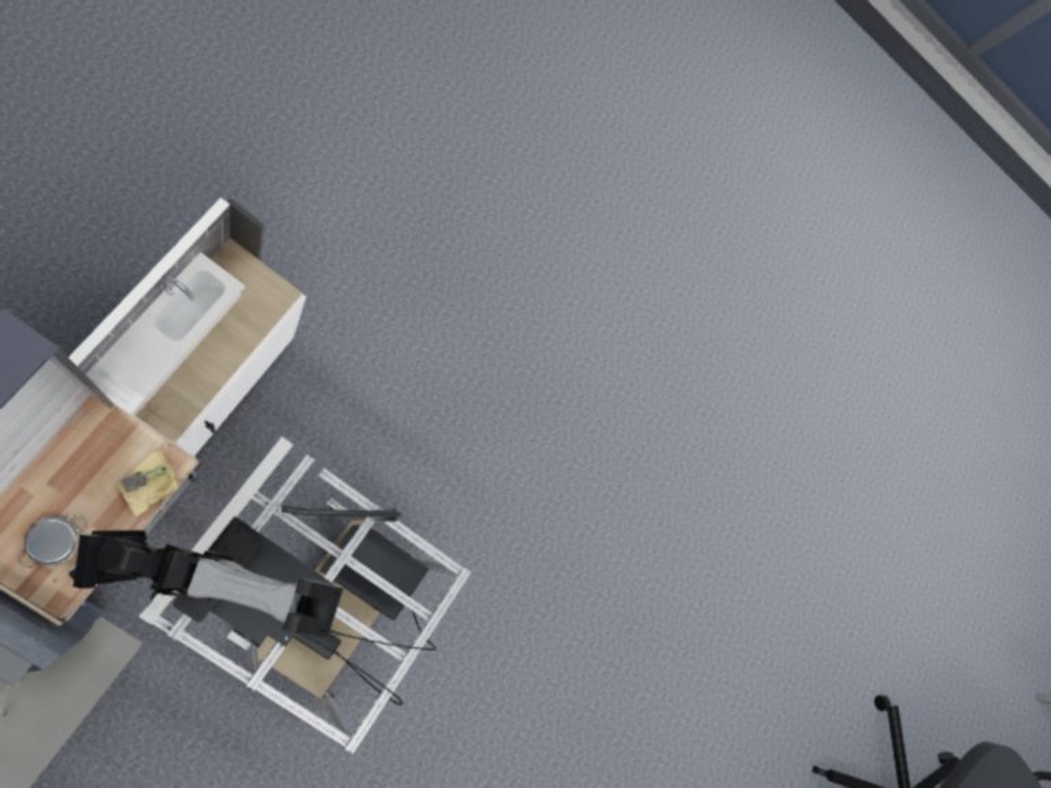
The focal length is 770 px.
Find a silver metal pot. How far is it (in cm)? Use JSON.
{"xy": [47, 541], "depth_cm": 151.9}
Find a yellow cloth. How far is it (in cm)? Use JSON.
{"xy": [145, 497], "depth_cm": 161.1}
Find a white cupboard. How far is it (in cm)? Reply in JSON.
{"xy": [226, 396], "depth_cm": 188.2}
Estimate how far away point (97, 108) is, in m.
2.270
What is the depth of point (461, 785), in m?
2.331
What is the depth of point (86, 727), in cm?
202.4
